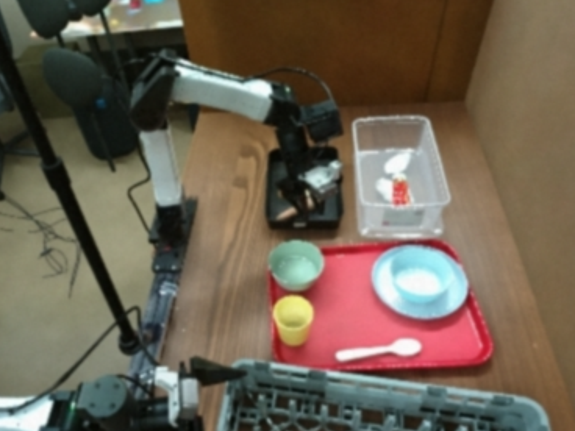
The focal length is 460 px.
How far away from the viewer does the mint green bowl located at (291, 266) sit? Answer in millimeters. Return JSON.
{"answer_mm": 1068}
Guess how far the point at (57, 35) is from the lens. Answer in millimeters. Return JSON.
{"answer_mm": 1908}
Depth reading at the point at (208, 117)? Answer in millimeters. Return JSON.
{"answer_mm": 1503}
Using depth, how far is the clear plastic bin located at (433, 199) from the yellow cup located at (288, 309)? Answer in millimeters. Return JSON.
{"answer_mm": 463}
distance camera the clear plastic bin located at (433, 199)
Answer in millimeters. Return JSON.
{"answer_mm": 1160}
